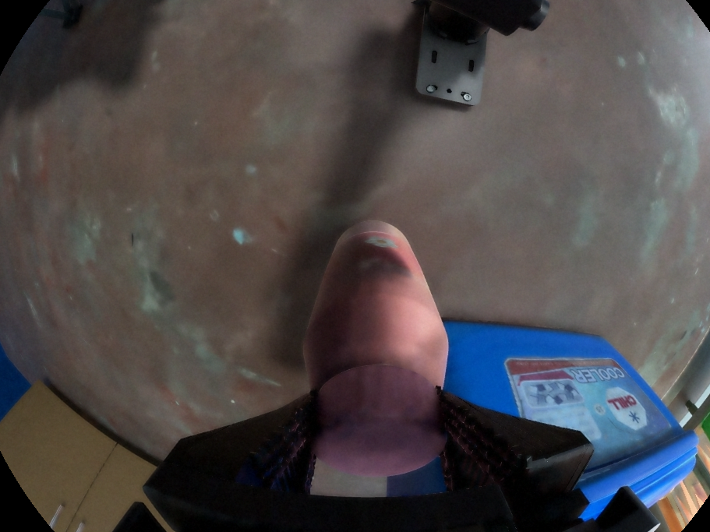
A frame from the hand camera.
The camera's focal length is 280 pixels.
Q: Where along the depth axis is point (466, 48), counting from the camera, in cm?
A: Roughly 21.8 cm.
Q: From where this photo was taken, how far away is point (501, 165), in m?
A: Roughly 0.286 m.
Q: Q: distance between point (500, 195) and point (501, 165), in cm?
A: Roughly 3.7 cm.
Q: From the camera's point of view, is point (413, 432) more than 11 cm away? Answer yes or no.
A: No.
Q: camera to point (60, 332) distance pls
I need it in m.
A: Roughly 0.499 m.
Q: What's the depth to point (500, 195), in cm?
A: Roughly 30.0 cm.
